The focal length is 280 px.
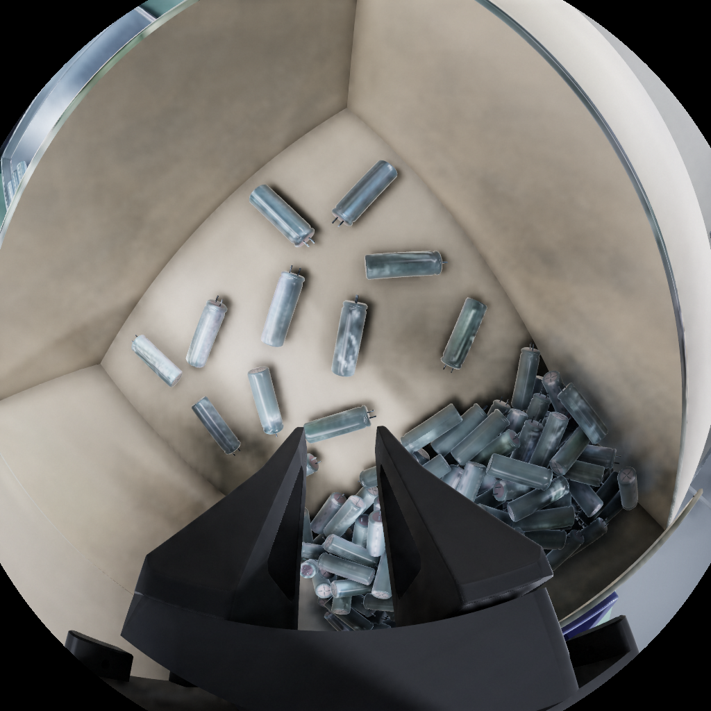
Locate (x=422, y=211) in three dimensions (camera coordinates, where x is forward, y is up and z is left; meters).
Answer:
(0.144, 0.082, -0.038)

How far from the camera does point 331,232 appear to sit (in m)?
0.147

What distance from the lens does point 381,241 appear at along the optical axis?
149mm

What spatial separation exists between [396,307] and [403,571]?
0.130 meters

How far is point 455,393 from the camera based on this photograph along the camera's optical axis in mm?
175

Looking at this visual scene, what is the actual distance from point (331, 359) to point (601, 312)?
0.142 metres

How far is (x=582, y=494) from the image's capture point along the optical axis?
0.407ft

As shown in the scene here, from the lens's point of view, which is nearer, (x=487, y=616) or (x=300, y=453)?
(x=487, y=616)

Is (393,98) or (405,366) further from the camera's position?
(405,366)

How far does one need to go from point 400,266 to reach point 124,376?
0.211m

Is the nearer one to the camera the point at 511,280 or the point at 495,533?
the point at 495,533

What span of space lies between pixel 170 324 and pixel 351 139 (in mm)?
161

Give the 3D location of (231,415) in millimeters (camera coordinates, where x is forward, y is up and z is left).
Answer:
(176, -40, 83)

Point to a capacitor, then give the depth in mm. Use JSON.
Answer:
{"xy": [353, 317], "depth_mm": 146}

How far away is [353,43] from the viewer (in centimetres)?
6.7

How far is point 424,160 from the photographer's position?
118 mm

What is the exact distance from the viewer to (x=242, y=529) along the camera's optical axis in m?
0.044

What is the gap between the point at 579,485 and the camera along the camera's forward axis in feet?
0.425
